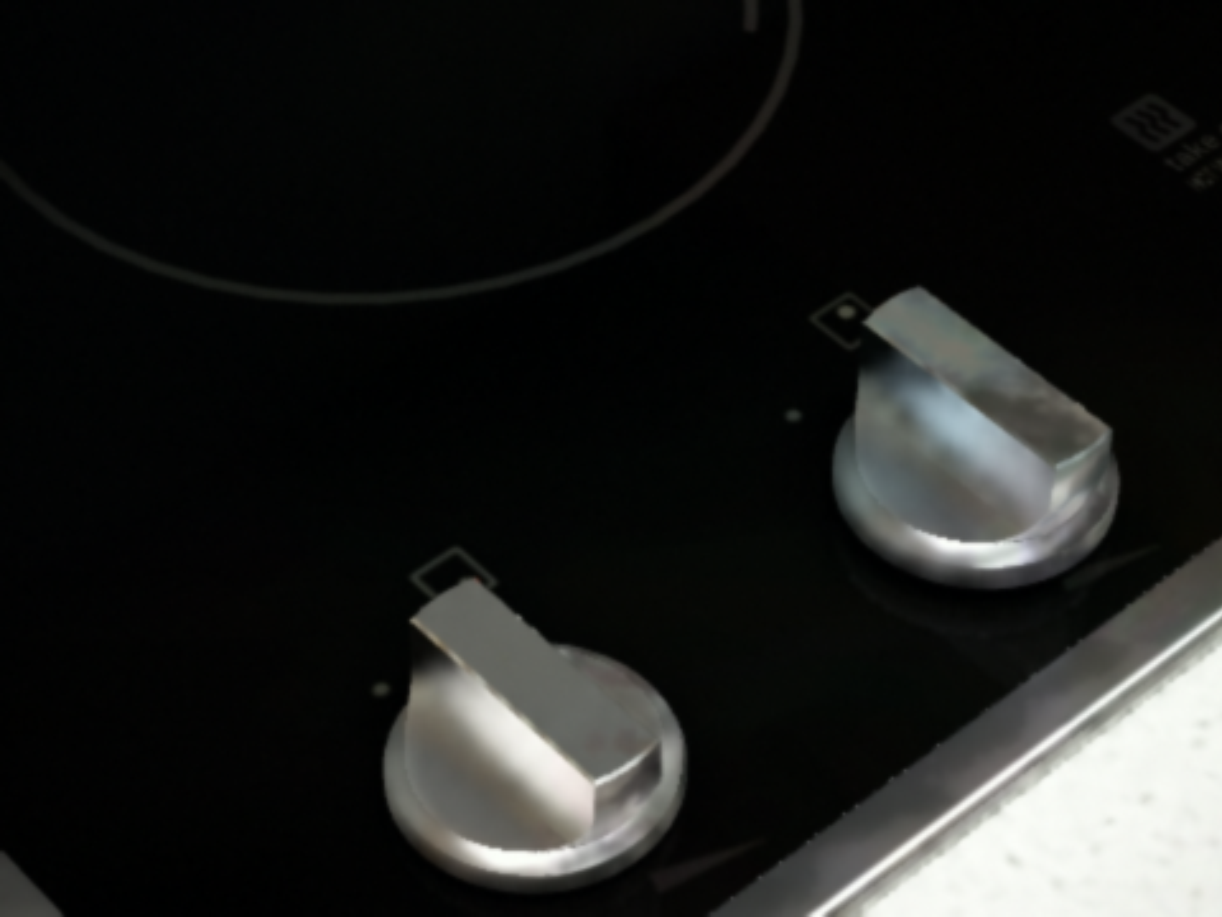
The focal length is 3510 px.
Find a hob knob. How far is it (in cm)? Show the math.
Location: (515, 811)
Edge pixels: (410, 695), (659, 841)
Size in pixels = √((659 - 410)² + (841 - 695)²) = 289 px
True size ≈ 3.9 cm
Distance = focal length × true size / size in pixels = 3510 × 3.9 / 289 = 47.4 cm
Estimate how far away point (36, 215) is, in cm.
54.5
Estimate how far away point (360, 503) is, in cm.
50.6
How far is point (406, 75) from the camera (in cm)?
57.1
